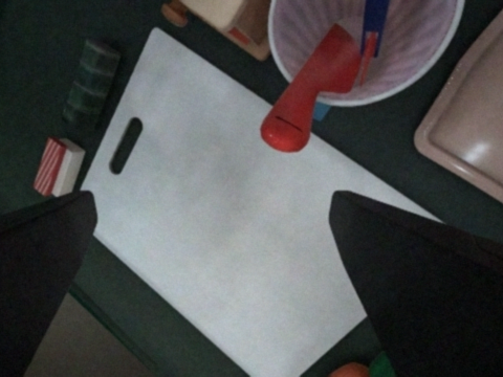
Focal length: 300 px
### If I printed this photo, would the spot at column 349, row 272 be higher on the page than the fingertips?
No.

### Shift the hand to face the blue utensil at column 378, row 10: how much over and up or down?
Right: 9.9cm, then up: 6.5cm.

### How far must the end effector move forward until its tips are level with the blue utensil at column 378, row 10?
Around 13.1cm.

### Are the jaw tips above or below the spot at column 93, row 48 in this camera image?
Below.

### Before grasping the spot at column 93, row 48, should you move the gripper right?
No.

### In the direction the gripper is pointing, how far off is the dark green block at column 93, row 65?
Around 28.2cm.

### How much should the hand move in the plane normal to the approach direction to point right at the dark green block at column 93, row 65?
Left: 13.9cm, then up: 2.9cm.

